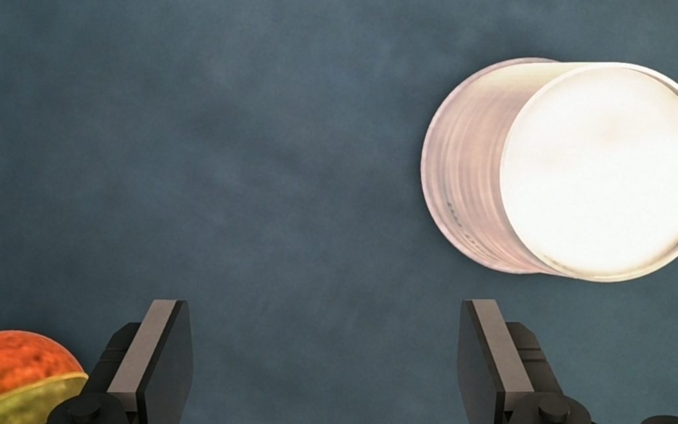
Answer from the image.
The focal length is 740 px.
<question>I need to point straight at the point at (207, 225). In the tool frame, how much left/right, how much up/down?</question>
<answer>Go 0.043 m to the left and 0.013 m down.</answer>
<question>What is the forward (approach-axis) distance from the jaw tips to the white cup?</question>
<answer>Approx. 0.033 m.</answer>
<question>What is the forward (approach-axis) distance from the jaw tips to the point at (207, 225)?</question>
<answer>Approx. 0.099 m.</answer>
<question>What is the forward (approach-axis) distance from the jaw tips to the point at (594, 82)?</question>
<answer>Approx. 0.038 m.</answer>
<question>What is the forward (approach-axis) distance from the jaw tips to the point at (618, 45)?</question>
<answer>Approx. 0.116 m.</answer>
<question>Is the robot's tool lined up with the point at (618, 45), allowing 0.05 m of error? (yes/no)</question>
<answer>no</answer>
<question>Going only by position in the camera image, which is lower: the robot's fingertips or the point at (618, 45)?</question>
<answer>The robot's fingertips are lower in the camera image.</answer>
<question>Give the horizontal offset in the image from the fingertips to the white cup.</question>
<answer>That's 0.069 m to the right.</answer>
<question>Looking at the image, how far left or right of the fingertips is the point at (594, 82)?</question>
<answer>Around 0.066 m to the right.</answer>
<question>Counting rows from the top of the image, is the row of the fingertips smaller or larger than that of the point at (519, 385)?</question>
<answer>The row number is smaller for the fingertips.</answer>
